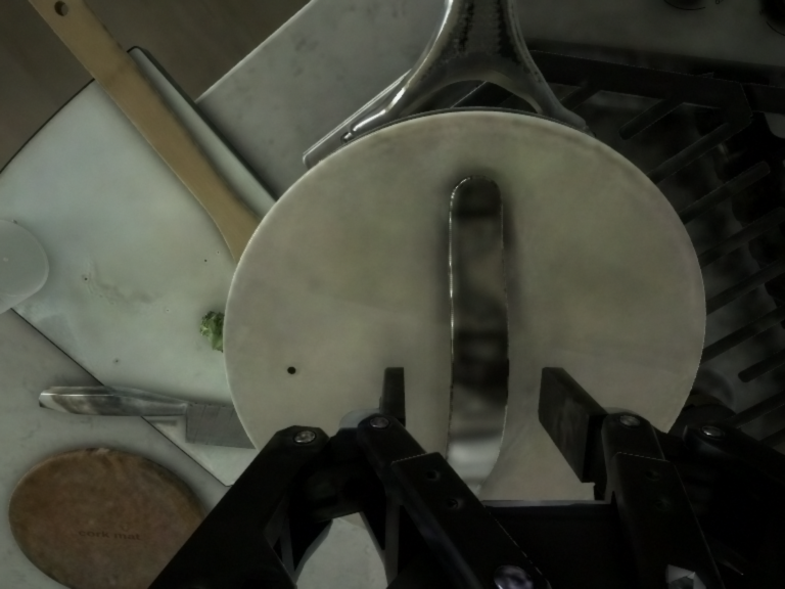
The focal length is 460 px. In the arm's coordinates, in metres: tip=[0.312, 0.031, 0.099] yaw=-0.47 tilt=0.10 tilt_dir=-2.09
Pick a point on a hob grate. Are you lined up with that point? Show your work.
Hob grate: at (764, 237)
Where the gripper would land: (461, 357)
Gap right in the picture ~ 0.233 m
Gap up in the picture ~ 0.018 m
Picture right, in the arm's axes = (cos(yaw), sin(yaw)) = (cos(-0.47), sin(-0.47)) = (0.892, -0.453)
Picture up, in the arm's axes = (-sin(yaw), cos(yaw)) = (0.453, 0.892)
Move = gap right * picture right + gap up * picture up = 0.233 * (0.892, -0.453) + 0.018 * (0.453, 0.892) = (0.216, -0.089) m
New position = tip + move = (0.312, 0.031) + (0.216, -0.089) = (0.528, -0.058) m
Length of the move = sqrt(0.216**2 + (-0.089)**2) = 0.234 m
Lined up (within 0.02 m)? 0.234 >= 0.02, so no
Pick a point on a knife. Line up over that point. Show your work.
Knife: at (212, 425)
Where the gripper would land: (461, 357)
Gap right in the picture ~ -0.176 m
Gap up in the picture ~ -0.151 m
Picture right, in the arm's axes = (cos(yaw), sin(yaw)) = (cos(-0.47), sin(-0.47)) = (0.892, -0.453)
Picture up, in the arm's axes = (-sin(yaw), cos(yaw)) = (0.453, 0.892)
Move = gap right * picture right + gap up * picture up = -0.176 * (0.892, -0.453) + (-0.151) * (0.453, 0.892) = (-0.225, -0.055) m
New position = tip + move = (0.312, 0.031) + (-0.225, -0.055) = (0.087, -0.024) m
Length of the move = sqrt((-0.225)**2 + (-0.055)**2) = 0.232 m
Lined up to begin with (within 0.02 m)? 0.232 >= 0.02, so no
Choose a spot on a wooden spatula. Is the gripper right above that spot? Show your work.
Wooden spatula: at (82, 32)
Where the gripper would land: (461, 357)
Gap right in the picture ~ -0.216 m
Gap up in the picture ~ 0.139 m
Picture right, in the arm's axes = (cos(yaw), sin(yaw)) = (cos(-0.47), sin(-0.47)) = (0.892, -0.453)
Picture up, in the arm's axes = (-sin(yaw), cos(yaw)) = (0.453, 0.892)
Move = gap right * picture right + gap up * picture up = -0.216 * (0.892, -0.453) + 0.139 * (0.453, 0.892) = (-0.130, 0.222) m
New position = tip + move = (0.312, 0.031) + (-0.130, 0.222) = (0.182, 0.253) m
Length of the move = sqrt((-0.130)**2 + 0.222**2) = 0.257 m
Lined up (within 0.02 m)? 0.257 >= 0.02, so no
